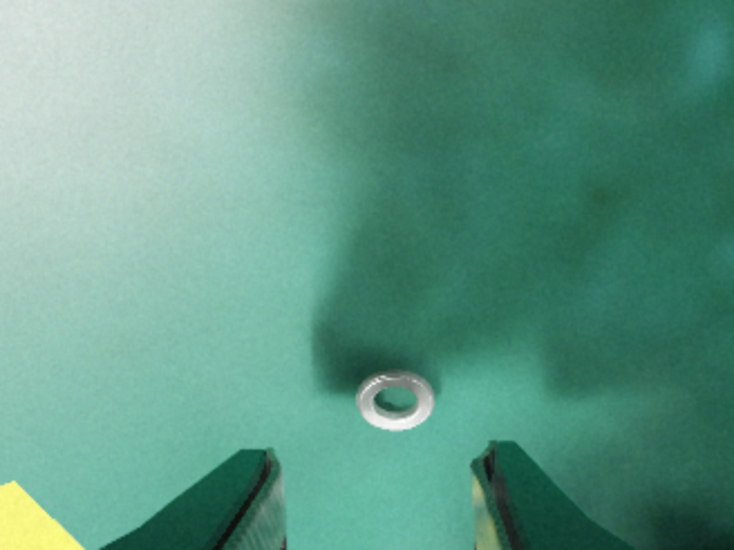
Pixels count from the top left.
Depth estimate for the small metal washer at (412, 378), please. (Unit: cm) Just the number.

17.0

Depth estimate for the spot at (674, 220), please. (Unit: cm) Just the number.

15.4

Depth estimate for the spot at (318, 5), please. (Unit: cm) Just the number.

13.8

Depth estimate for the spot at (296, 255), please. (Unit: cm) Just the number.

16.0

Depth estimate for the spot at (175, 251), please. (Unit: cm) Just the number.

16.0

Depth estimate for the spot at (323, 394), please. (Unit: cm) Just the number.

17.5

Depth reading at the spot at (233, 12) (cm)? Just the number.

13.9

